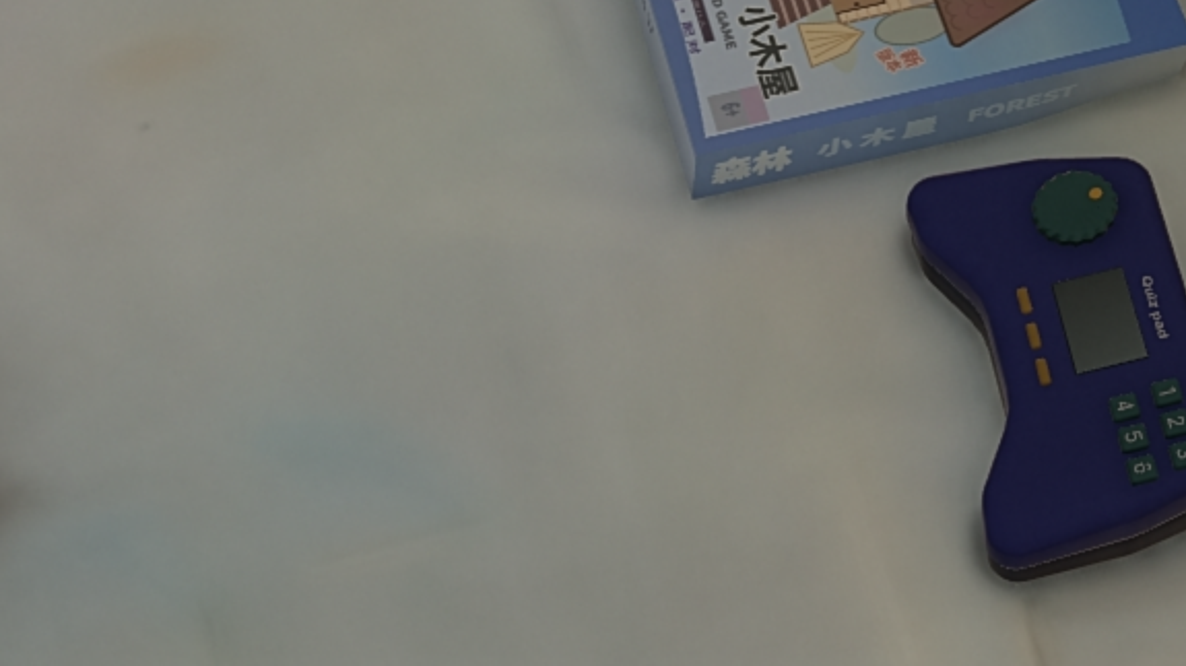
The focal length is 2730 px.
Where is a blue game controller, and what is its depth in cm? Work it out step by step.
Location: (1081, 454)
Opposite edges: (1028, 161), (1122, 556)
Span in pixels = √((1122 - 1028)² + (556 - 161)²) = 406 px
Actual span ≈ 14.2 cm
Distance from the camera = focal length · actual span / span in pixels = 2730 · 14.2 / 406 = 95.5 cm
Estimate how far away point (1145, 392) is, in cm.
89.1
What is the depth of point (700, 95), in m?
1.00
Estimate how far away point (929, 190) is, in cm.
96.0
